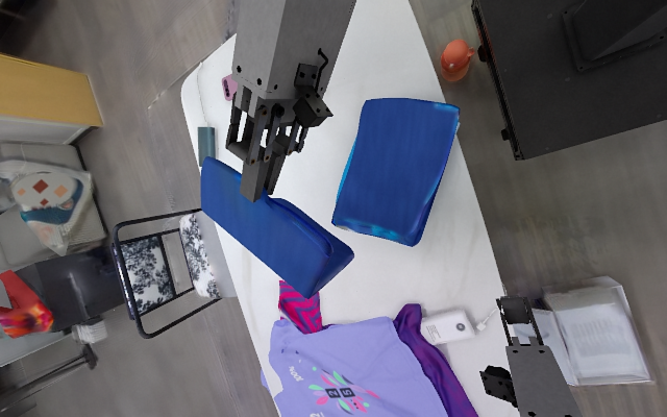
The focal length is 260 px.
Is the camera closer to the chair at (x=147, y=251) than to the spot at pixel (x=589, y=100)? (Y/N) -> N
Need to know if the white power bank at (x=441, y=330) is further from the camera than the spot at pixel (x=133, y=252). (Y/N) -> N
Estimate how far from the lens the spot at pixel (x=250, y=175) is. Answer in inches. -> 11.2
Distance, the white power bank at (x=441, y=330) to the chair at (x=147, y=251), in inches? -> 54.2
Distance, the spot at pixel (x=589, y=100) to the spot at pixel (x=415, y=203), in inches? -> 23.9
So how far away from us is the spot at pixel (x=380, y=172) in this picture, in inches? -> 26.2
